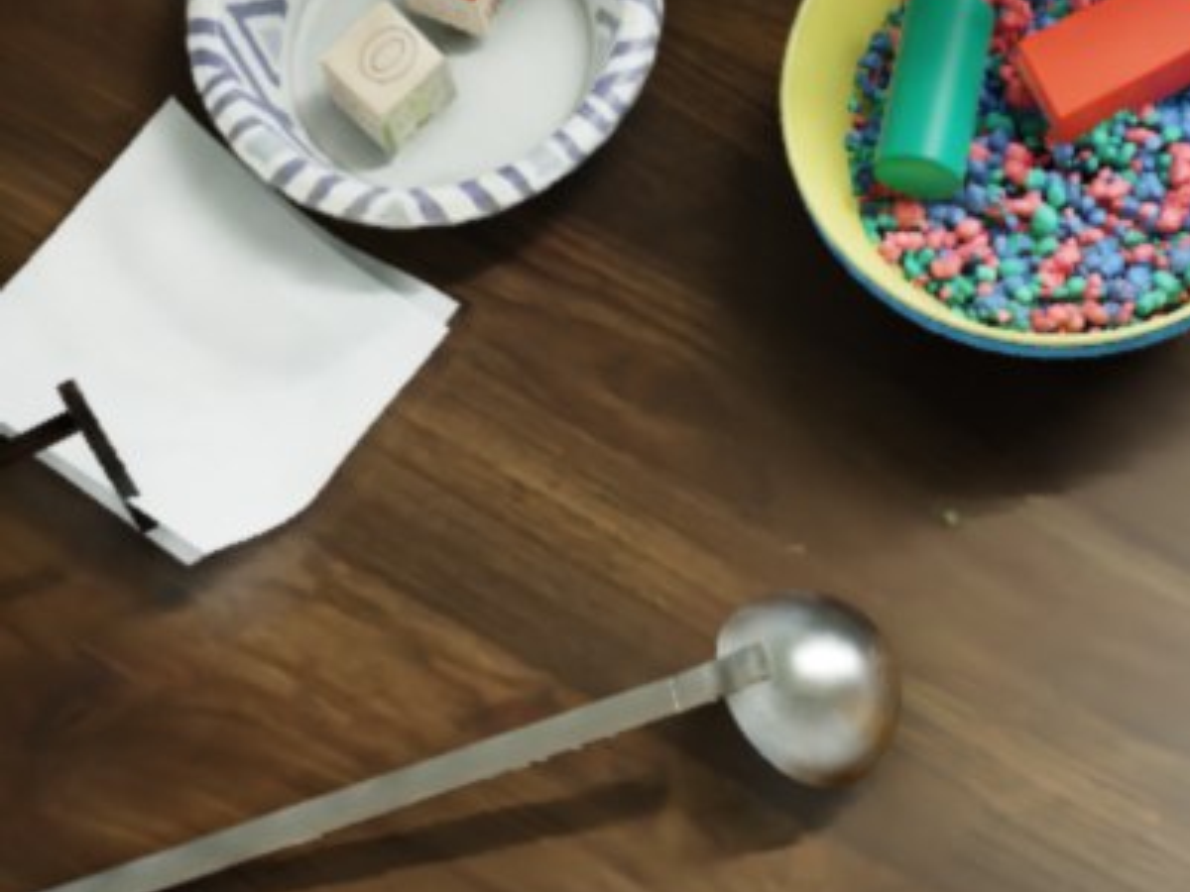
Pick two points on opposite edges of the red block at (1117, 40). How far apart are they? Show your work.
Actual span ≈ 3.8 cm
Edge pixels: (1096, 0), (1150, 103)
Apparent span = sqrt((1150 - 1096)^2 + (103 - 0)^2) = 116 px
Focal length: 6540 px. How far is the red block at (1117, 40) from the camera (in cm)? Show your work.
Depth = focal length * actual span / apparent span = 6540 * 3.8 / 116 = 214.2 cm
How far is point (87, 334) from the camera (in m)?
2.08
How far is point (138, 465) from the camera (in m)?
2.05
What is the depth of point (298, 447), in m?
2.07
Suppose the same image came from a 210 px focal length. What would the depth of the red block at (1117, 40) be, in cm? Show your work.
Depth = focal length * actual span / apparent span = 210 * 3.8 / 116 = 6.9 cm
